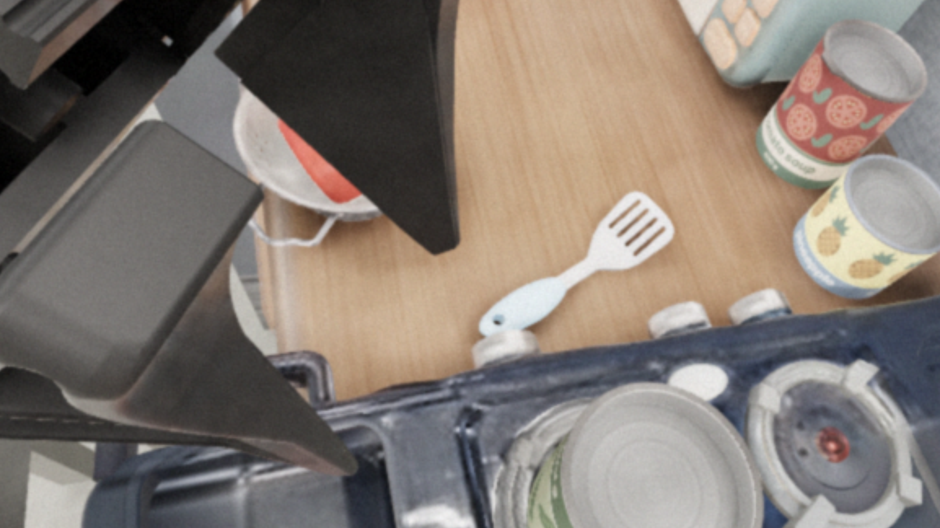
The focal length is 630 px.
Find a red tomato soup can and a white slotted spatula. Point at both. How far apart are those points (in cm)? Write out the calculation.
Red tomato soup can: at (805, 131), depth ≈ 36.6 cm
White slotted spatula: at (606, 248), depth ≈ 34.3 cm
Difference in the image plane ≈ 13.8 cm
Depth difference = 36.6 - 34.3 = 2.3 cm
Straight-line distance = √(difference in the image plane² + depth difference²) = √(13.8² + 2.3²) = 14.0 cm
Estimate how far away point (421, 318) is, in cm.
30.6
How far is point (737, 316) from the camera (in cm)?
31.3
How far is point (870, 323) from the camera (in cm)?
30.3
